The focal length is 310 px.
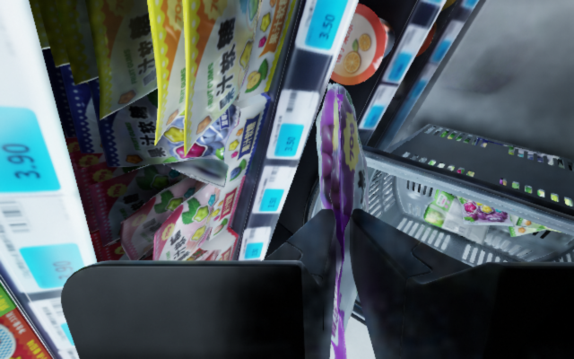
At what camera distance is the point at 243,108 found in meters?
0.255

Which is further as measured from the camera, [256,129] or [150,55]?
[256,129]

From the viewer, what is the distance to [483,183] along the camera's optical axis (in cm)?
40.6

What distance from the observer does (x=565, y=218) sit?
36.5cm

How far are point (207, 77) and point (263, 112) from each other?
11.6cm

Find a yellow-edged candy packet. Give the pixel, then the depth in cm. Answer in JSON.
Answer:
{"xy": [213, 69], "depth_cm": 16.9}

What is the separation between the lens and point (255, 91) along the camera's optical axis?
261 millimetres

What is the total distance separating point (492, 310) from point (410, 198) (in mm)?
869

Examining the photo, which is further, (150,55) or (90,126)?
(90,126)

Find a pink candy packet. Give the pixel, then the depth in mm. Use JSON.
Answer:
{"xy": [181, 223], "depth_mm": 298}

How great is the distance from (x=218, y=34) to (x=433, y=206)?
790 millimetres

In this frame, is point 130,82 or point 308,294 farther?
point 130,82

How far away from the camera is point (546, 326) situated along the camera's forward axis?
0.106ft

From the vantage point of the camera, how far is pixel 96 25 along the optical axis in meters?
0.154

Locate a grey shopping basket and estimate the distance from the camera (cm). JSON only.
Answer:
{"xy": [508, 166], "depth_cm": 54.3}

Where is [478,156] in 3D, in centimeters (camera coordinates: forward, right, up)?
(57.5, 35.4, 4.2)

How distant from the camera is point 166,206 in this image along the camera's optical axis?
33.4 centimetres

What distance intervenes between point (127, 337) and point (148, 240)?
0.346 metres

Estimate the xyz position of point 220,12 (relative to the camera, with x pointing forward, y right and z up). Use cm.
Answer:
(14.7, -3.2, 7.9)

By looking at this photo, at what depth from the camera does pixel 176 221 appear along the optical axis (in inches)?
11.28
